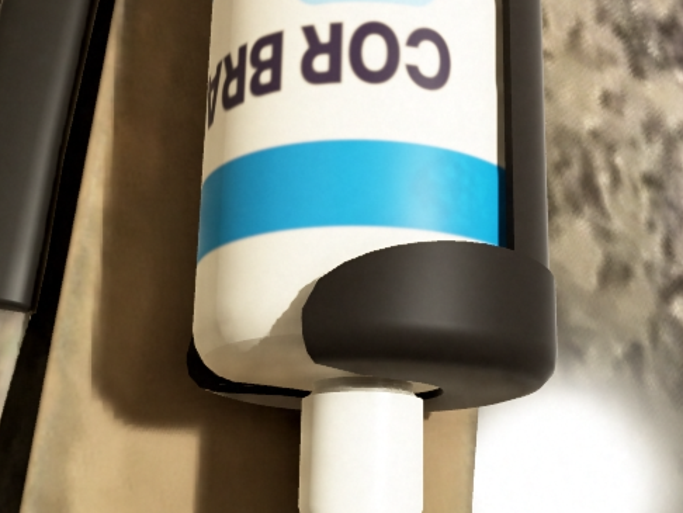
<question>Say the depth of the black handled knife @ column 17, row 201.</question>
<answer>about 173 millimeters</answer>
<question>Say the depth of the white sealant nozzle @ column 354, row 501.</question>
<answer>about 124 millimeters</answer>
<question>Say the depth of the black caulking gun @ column 460, row 328.</question>
<answer>about 114 millimeters</answer>
<question>Say the depth of the spot at pixel column 131, row 336.</question>
<answer>about 159 millimeters</answer>
<question>Say the depth of the spot at pixel column 642, row 47.</question>
<answer>about 220 millimeters</answer>
<question>Say the depth of the spot at pixel column 101, row 408.</question>
<answer>about 155 millimeters</answer>
